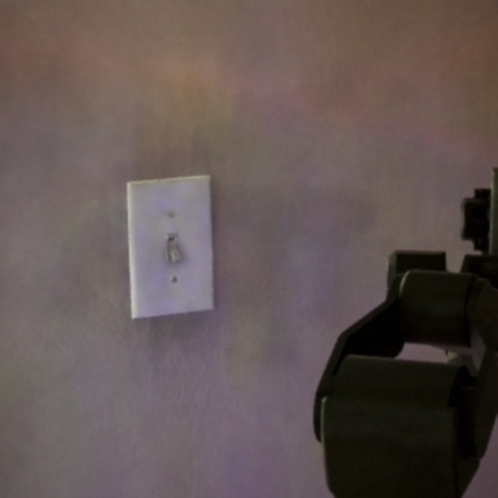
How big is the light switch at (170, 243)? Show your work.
Actual size ≈ 12.4 cm
Endpoints: (168, 179), (173, 313)
Apparent size = √((173 − 168)² + (313 − 179)²) = 134 px
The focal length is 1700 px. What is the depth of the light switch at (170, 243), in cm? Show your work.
Distance = focal length × actual size ÷ apparent size = 1700 × 12.4 ÷ 134 = 157.3 cm
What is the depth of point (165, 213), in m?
1.533
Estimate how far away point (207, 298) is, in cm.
156.2
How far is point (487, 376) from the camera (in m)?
0.839
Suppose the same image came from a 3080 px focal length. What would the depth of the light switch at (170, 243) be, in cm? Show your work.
Distance = focal length × actual size ÷ apparent size = 3080 × 12.4 ÷ 134 = 285.0 cm
